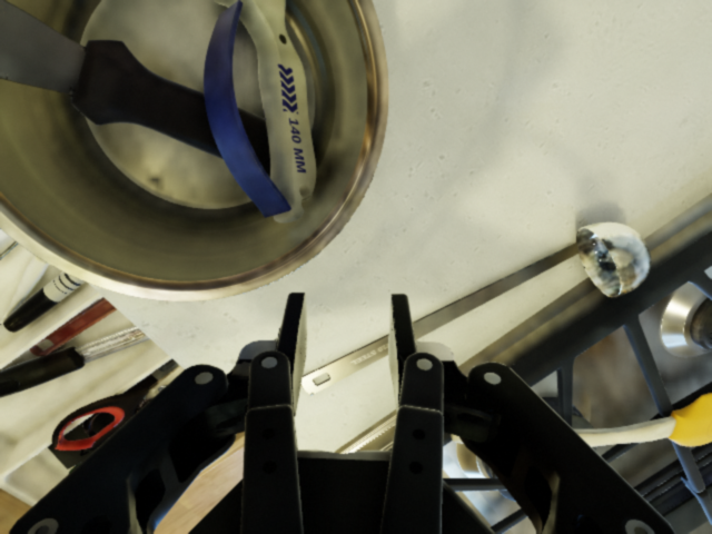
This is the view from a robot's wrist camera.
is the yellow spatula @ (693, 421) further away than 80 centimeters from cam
No
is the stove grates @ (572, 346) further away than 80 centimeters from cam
No
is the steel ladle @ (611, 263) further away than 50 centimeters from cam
No
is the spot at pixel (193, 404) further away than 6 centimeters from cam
Yes
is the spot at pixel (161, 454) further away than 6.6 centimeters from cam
Yes
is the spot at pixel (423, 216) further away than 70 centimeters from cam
No
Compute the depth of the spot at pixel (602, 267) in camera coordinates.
35.7 centimeters
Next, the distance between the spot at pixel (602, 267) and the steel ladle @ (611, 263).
0.7 centimeters
